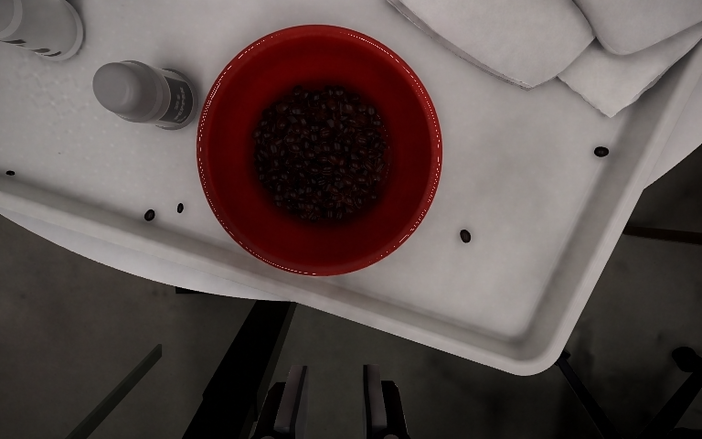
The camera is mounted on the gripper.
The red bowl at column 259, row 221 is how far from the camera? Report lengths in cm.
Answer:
27.7 centimetres
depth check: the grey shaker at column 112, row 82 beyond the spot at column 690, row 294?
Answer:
no
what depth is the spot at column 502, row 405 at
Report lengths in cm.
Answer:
117.8 centimetres
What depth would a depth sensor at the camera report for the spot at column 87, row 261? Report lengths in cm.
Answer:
108.3 centimetres
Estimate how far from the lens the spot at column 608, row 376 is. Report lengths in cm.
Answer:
115.6 centimetres
